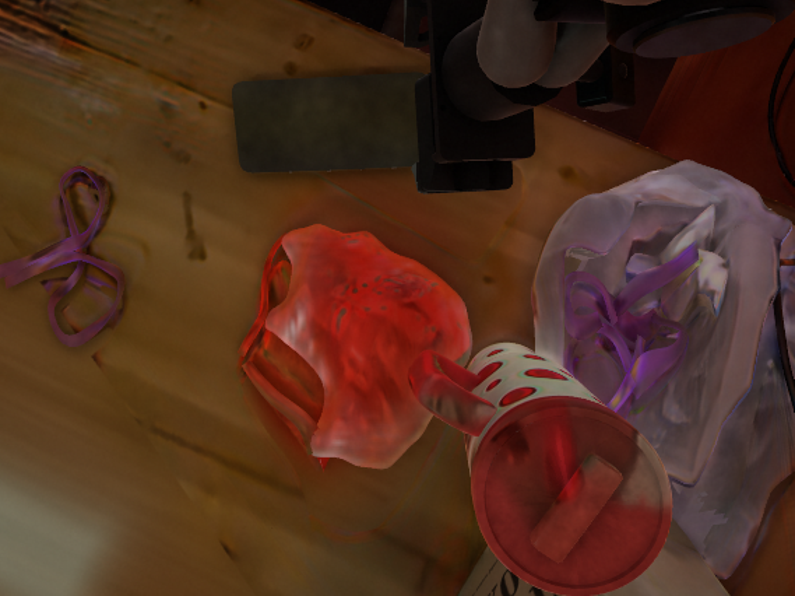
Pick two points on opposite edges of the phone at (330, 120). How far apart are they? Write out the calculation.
True span ≈ 7.9 cm
Edges: (328, 77), (333, 170)
Span in pixels = sqrt((333 - 328)^2 + (170 - 77)^2) = 93 px
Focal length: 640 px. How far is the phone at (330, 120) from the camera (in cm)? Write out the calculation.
Distance from the camera = focal length * true span / span in pixels = 640 * 7.9 / 93 = 54.4 cm
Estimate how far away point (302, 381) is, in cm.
56.5
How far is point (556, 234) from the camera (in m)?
0.50
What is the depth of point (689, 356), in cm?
48.4
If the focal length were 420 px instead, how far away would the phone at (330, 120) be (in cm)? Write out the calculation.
Distance from the camera = focal length * true span / span in pixels = 420 * 7.9 / 93 = 35.7 cm
